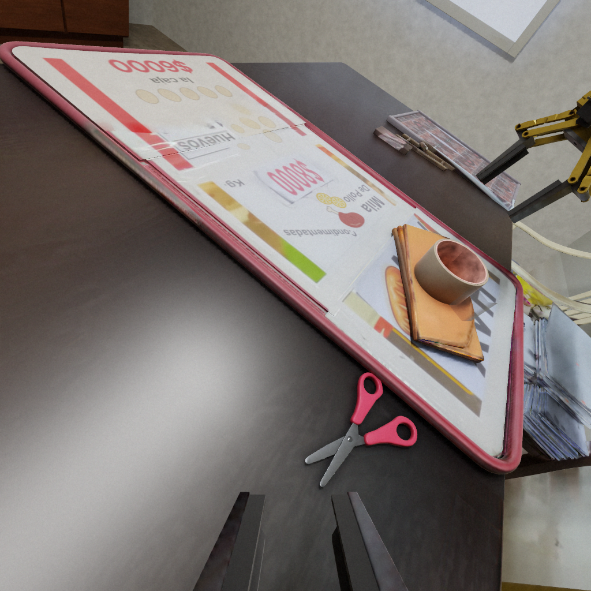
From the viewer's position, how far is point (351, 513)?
0.414ft

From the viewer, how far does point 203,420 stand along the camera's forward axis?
0.257 meters

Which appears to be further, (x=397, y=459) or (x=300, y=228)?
(x=300, y=228)

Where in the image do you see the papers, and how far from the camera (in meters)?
(540,341), 0.970 meters

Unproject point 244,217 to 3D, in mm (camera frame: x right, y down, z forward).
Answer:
(-69, -106, 416)

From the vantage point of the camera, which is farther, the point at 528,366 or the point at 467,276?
the point at 528,366

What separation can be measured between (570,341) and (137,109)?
4.333 feet

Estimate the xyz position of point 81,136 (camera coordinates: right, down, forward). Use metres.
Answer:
(-0.282, -0.210, 0.404)

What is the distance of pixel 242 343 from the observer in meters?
0.314

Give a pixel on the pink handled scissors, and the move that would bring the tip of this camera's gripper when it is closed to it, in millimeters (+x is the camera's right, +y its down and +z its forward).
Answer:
[339, 450], offset (39, 41, 142)

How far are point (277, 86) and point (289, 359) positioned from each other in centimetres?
77.8

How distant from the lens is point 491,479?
1.091 ft

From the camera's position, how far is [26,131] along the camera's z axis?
1.221 feet

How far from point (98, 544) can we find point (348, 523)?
17.4 centimetres

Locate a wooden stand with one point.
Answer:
(436, 159)

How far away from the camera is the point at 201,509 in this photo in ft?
0.726

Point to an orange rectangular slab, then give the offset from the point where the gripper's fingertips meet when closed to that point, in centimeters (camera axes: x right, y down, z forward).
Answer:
(464, 341), offset (22.0, -4.1, 26.2)

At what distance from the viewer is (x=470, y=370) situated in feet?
1.332

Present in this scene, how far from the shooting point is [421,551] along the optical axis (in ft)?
0.859

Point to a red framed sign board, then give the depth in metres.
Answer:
(344,272), 0.426 metres

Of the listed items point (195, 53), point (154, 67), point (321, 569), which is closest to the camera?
point (321, 569)

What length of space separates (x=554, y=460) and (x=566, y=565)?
1.102ft
